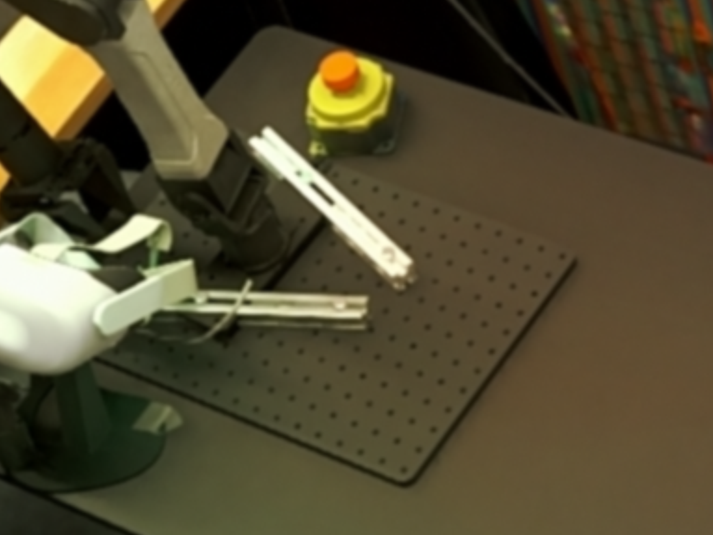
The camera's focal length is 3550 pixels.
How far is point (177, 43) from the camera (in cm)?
458.0
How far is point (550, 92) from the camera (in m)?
4.440
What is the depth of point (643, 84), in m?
4.385
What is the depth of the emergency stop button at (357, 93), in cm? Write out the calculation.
Real span ≈ 10.0 cm
Endpoints: (357, 58), (357, 156)
Span in the image = 156 − 58 = 98 px
Distance = focal length × real span / span in the image = 3550 × 10.0 / 98 = 362.2 cm
